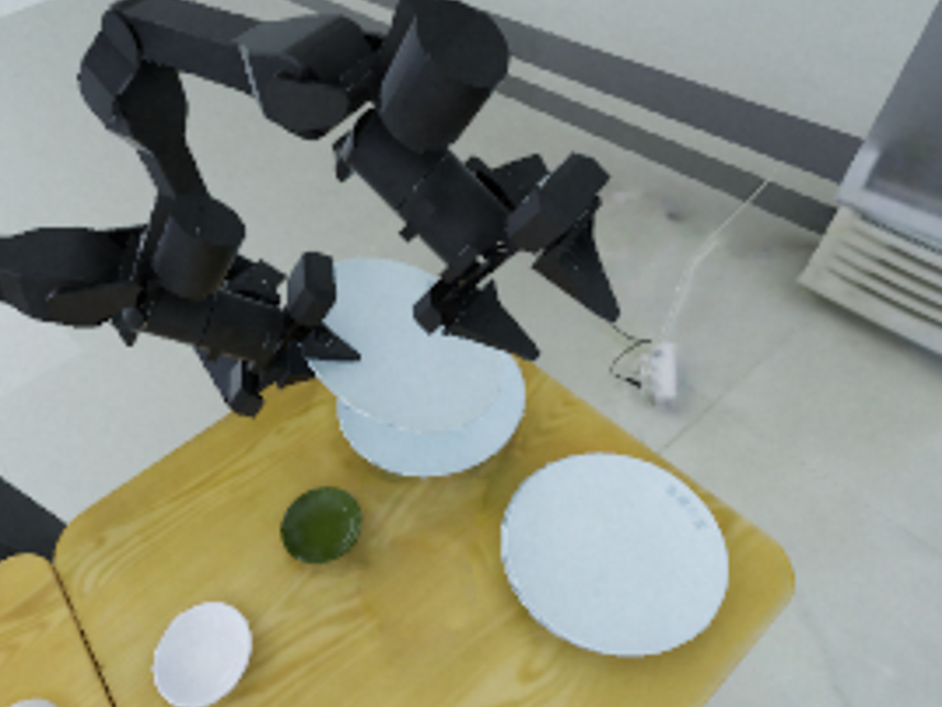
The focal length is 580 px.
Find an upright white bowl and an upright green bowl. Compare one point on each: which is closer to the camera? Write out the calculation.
Upright white bowl: pixel (187, 677), depth ≈ 55.9 cm
Upright green bowl: pixel (334, 530), depth ≈ 63.8 cm
Comparison: 55.9 < 63.8
Answer: upright white bowl
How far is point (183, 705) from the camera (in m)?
0.53
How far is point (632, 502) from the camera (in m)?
0.60
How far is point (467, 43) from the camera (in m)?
0.31
